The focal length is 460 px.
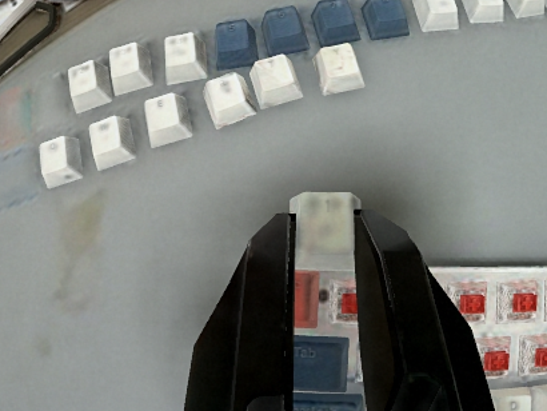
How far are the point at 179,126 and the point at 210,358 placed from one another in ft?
0.399

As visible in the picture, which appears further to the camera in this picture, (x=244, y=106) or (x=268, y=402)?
(x=244, y=106)

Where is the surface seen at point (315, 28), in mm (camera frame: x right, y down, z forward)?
(18, -76, 189)

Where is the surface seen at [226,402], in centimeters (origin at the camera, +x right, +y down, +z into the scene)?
(-0.7, 2.9, 6.5)

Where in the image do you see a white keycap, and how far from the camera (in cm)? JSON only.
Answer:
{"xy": [276, 79], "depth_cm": 17.7}

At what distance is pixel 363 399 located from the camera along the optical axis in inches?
5.59

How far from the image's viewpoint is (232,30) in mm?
181

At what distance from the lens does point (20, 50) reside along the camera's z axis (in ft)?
0.643

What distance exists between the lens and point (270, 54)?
0.611 feet

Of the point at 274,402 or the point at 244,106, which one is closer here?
the point at 274,402

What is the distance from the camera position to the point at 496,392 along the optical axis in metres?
0.130

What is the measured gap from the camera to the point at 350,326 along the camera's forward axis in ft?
0.480

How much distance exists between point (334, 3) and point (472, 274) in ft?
0.399

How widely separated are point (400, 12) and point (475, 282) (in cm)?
11.3

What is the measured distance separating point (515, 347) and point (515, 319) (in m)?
0.011

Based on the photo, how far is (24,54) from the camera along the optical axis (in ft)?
0.649

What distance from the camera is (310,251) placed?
106 millimetres
